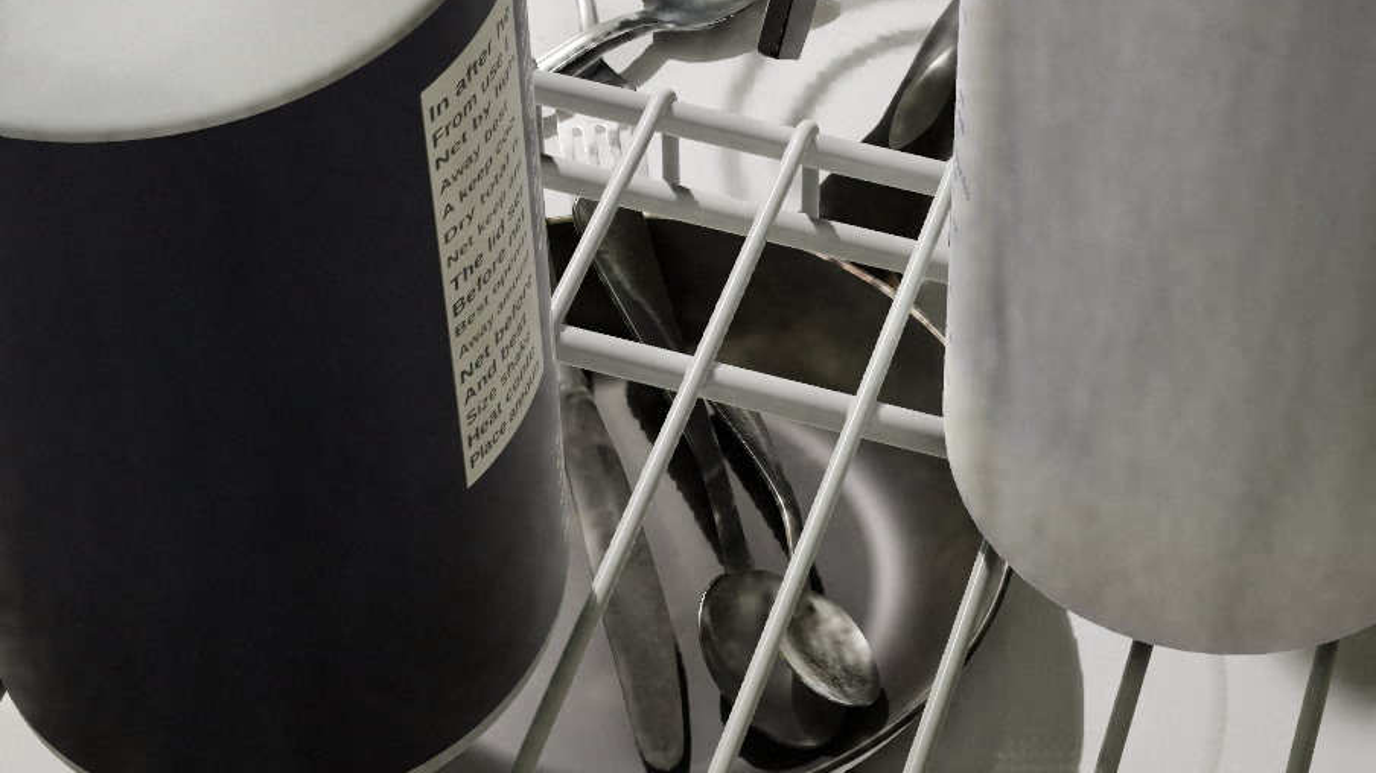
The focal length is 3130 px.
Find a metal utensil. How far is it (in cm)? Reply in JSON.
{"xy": [638, 582], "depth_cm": 80.5}
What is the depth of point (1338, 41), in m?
0.347
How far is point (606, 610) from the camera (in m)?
0.800
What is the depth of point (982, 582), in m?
0.450
